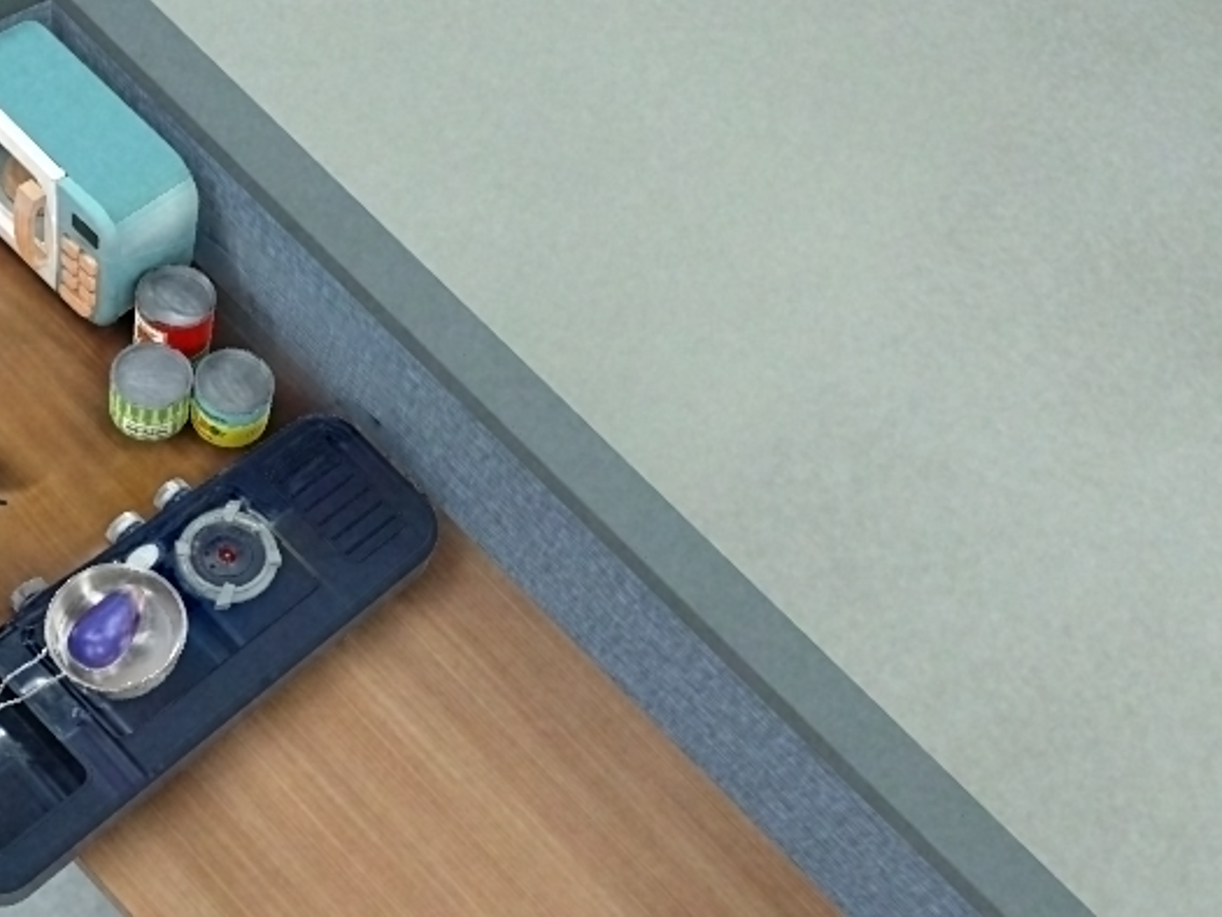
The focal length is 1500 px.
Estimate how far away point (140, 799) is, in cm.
106.3
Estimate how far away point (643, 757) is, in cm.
120.2
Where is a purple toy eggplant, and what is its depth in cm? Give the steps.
Location: (112, 622)
Edge pixels: (74, 662), (143, 593)
Apparent size = sqrt((143 - 74)^2 + (662 - 593)^2) = 98 px
True size: about 6.9 cm
Depth = focal length * true size / apparent size = 1500 * 6.9 / 98 = 105.6 cm
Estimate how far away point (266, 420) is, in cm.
124.2
